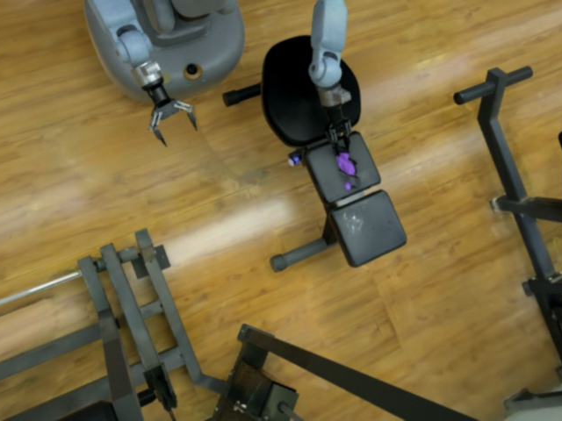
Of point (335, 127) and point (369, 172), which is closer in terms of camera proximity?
point (335, 127)

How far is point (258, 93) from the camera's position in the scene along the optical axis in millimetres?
2284

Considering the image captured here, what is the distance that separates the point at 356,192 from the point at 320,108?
1.071ft

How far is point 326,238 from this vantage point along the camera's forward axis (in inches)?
88.88

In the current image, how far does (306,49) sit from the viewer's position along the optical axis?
1925 mm

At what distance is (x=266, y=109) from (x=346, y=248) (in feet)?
1.827

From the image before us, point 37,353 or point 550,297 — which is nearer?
point 37,353

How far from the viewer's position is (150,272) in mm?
2033

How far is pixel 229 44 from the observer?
6.659 ft

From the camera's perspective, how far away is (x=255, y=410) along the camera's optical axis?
5.580 ft

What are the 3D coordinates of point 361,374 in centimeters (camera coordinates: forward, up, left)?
(119.4, -36.1, -17.7)

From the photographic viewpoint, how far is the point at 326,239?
2.261 metres

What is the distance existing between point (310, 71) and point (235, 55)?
452 mm

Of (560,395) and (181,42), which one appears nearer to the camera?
(181,42)

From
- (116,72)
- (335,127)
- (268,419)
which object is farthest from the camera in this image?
(116,72)

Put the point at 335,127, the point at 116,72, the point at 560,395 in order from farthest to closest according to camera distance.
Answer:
the point at 560,395 → the point at 116,72 → the point at 335,127

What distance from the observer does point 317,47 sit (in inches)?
66.85

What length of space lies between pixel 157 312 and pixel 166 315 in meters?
0.034

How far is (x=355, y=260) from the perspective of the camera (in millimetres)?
1871

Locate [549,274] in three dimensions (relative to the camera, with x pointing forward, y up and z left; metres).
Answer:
(2.490, -0.290, -1.224)

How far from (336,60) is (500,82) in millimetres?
973

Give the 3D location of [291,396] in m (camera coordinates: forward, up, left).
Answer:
(1.664, -0.572, -0.031)

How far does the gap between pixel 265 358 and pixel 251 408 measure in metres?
0.387
